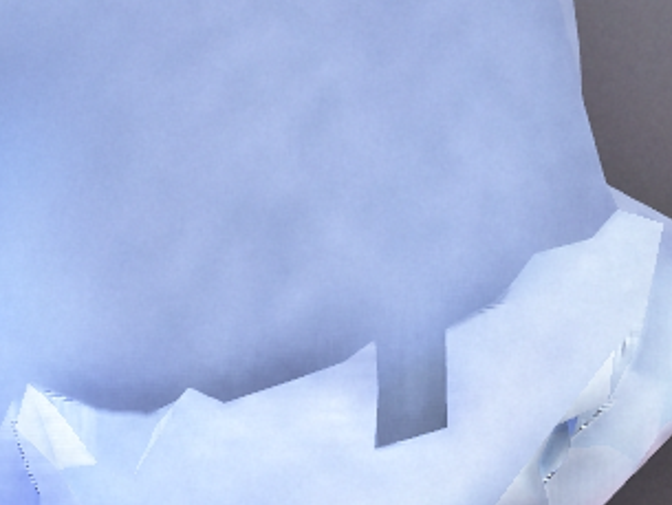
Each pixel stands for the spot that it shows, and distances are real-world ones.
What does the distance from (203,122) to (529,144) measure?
32 millimetres

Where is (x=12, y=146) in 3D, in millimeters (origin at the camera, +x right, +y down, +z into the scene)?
(-31, -10, 76)

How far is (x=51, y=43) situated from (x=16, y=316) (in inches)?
1.04

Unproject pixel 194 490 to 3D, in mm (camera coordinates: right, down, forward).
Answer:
(-10, 17, 61)

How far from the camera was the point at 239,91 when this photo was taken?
76mm

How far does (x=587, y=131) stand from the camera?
0.285ft

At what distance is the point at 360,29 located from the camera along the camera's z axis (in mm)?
78

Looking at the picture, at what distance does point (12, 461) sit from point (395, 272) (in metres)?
0.039

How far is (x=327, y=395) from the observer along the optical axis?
0.059m

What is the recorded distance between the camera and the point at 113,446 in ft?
0.217

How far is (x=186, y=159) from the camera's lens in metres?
0.076

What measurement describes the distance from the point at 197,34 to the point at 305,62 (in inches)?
0.42

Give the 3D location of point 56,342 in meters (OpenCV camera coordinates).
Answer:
(-0.026, 0.009, 0.077)

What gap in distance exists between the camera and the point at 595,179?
87mm

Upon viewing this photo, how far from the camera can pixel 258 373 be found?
0.077m

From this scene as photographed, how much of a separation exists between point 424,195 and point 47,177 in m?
0.036

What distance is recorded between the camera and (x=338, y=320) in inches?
2.99
